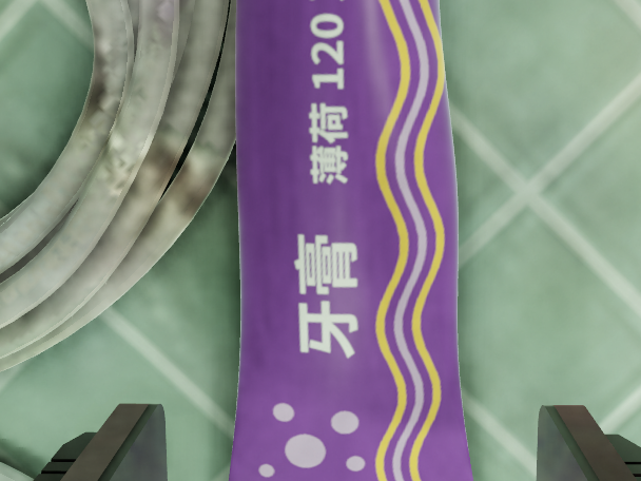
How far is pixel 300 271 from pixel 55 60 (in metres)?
0.07

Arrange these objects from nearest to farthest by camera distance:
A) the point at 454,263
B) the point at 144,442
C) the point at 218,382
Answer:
the point at 144,442, the point at 454,263, the point at 218,382

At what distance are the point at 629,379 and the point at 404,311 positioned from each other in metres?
0.06

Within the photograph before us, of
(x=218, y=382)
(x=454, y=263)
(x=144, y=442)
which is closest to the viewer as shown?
(x=144, y=442)

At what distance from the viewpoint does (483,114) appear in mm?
174

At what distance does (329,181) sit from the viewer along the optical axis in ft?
0.51

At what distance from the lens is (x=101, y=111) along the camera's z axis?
16.3 cm

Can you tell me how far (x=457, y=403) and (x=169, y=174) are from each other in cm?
7.2

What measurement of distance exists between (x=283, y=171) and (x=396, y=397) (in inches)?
1.97

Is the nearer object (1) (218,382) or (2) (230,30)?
(2) (230,30)

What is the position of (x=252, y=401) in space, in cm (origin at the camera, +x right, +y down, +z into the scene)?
(-1.3, 3.2, 17.5)

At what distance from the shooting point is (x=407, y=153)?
15.3 centimetres

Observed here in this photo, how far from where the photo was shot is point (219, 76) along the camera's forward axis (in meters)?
0.17

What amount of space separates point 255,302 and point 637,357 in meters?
0.08

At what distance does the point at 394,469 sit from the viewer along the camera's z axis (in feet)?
0.59

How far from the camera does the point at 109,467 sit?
12.4 centimetres

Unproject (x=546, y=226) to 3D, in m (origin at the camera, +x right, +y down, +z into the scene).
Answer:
(0.046, -0.003, 0.178)

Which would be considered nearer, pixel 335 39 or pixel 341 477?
pixel 335 39

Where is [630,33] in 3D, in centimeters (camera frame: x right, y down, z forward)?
(6.1, -4.0, 17.0)

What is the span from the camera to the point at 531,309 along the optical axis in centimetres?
18.1

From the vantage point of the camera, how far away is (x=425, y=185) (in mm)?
157

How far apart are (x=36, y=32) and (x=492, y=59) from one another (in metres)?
0.09

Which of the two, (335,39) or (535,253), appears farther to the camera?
(535,253)
